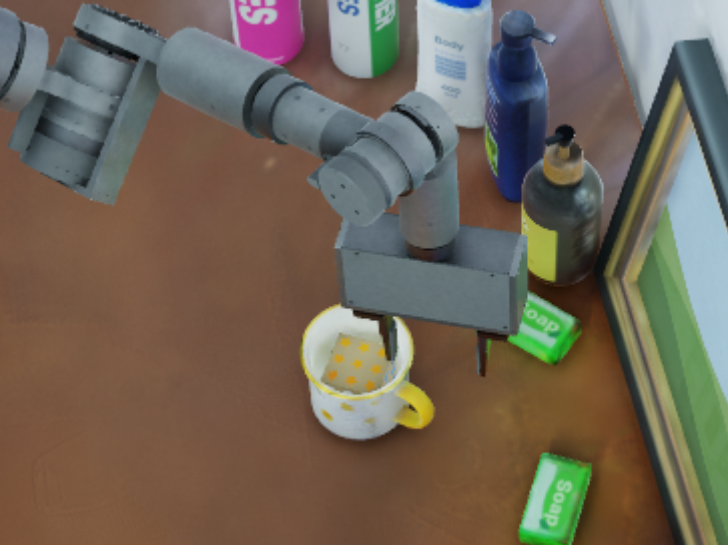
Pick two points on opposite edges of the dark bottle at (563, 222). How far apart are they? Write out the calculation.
True size ≈ 7.1 cm
Opposite edges: (521, 222), (601, 222)
Apparent size = 601 - 521 = 80 px
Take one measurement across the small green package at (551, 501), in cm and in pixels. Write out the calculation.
True size ≈ 4.7 cm
Opposite edges: (529, 495), (581, 510)
Apparent size = sqrt((581 - 529)^2 + (510 - 495)^2) = 54 px
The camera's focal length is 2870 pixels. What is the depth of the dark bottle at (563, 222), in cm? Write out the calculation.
Distance = focal length * true size / apparent size = 2870 * 7.1 / 80 = 254.7 cm
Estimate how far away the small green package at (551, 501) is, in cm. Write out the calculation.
Distance = focal length * true size / apparent size = 2870 * 4.7 / 54 = 249.8 cm
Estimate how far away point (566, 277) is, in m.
2.608
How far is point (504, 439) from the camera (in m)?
2.552
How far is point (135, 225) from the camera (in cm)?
268.5
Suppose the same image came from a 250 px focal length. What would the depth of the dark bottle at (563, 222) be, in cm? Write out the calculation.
Distance = focal length * true size / apparent size = 250 * 7.1 / 80 = 22.2 cm
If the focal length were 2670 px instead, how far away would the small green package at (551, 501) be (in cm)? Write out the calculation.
Distance = focal length * true size / apparent size = 2670 * 4.7 / 54 = 232.4 cm
